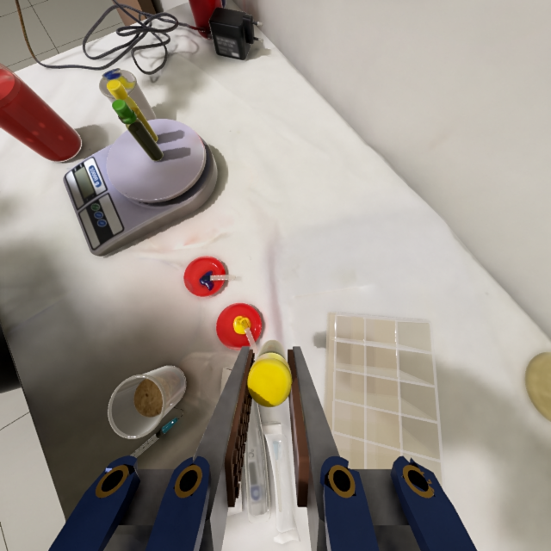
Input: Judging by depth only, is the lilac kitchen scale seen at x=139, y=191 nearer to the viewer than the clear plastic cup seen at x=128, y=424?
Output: No.
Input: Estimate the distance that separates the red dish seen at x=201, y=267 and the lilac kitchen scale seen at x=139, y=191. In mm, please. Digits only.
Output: 132
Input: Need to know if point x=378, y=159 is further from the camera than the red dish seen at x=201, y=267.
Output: Yes.
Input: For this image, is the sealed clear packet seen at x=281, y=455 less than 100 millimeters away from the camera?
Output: No.
